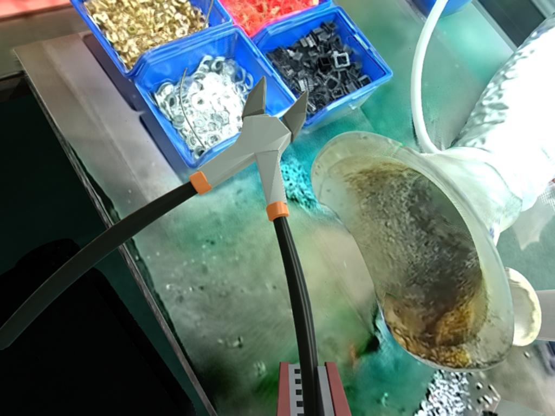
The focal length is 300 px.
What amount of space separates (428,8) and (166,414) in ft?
2.909

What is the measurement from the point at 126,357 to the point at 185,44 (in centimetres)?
60.9

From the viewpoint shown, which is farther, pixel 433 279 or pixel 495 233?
pixel 433 279

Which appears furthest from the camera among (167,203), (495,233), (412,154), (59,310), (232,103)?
(59,310)

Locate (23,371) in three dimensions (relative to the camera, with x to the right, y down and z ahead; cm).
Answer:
(-48.4, 31.2, 58.1)

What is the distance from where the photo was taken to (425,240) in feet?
1.112

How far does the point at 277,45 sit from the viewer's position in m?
0.374

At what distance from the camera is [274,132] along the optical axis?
12.8cm

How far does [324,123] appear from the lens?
397 mm

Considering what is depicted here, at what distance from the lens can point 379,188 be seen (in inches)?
13.33

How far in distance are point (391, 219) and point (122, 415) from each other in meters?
0.637

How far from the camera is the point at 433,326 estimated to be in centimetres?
28.1

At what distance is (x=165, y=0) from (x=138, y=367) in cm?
65.0

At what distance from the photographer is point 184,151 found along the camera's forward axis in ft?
0.992

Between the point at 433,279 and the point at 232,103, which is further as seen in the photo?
the point at 232,103

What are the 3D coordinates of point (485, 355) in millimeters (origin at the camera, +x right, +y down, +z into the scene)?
(150, 106, 219)

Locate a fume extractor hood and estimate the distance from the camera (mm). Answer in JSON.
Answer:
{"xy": [419, 259], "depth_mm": 332}

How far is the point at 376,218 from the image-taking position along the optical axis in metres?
0.334
